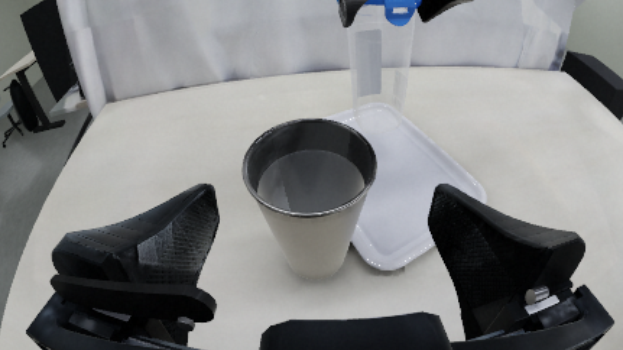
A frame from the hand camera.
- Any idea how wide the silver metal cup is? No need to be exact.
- 8 cm
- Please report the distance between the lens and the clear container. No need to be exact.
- 27 cm
